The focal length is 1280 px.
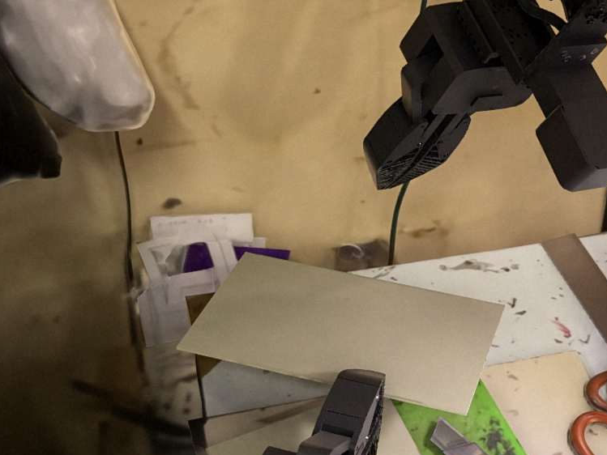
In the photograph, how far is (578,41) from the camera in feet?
2.429

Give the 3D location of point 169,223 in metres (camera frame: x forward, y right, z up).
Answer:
(1.154, -0.121, 0.003)

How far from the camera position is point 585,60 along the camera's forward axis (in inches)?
29.87

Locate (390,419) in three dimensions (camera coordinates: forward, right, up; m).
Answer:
(0.860, 0.058, -0.129)

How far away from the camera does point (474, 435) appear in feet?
2.810

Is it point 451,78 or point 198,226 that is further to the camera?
point 198,226

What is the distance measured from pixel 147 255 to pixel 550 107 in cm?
48.7

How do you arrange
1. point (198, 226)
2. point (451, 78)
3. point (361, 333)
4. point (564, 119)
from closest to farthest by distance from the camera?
point (564, 119) → point (451, 78) → point (361, 333) → point (198, 226)

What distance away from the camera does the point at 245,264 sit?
92.2 centimetres

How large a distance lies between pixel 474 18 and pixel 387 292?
212 millimetres

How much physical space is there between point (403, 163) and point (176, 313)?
35.8 cm

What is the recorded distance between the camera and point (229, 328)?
0.851 meters

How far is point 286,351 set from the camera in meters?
0.831

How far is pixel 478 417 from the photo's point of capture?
2.842ft

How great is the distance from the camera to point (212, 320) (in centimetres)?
85.9

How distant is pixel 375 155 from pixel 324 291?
0.333 feet

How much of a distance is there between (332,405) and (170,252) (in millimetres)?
425

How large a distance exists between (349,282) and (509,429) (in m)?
0.150

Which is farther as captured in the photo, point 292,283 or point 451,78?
point 292,283

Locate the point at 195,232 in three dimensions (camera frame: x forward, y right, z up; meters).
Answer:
(1.150, -0.097, -0.005)

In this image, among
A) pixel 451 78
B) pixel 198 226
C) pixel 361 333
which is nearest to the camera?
pixel 451 78

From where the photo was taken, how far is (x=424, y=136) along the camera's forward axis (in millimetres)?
871

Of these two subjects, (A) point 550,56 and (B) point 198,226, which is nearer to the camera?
(A) point 550,56
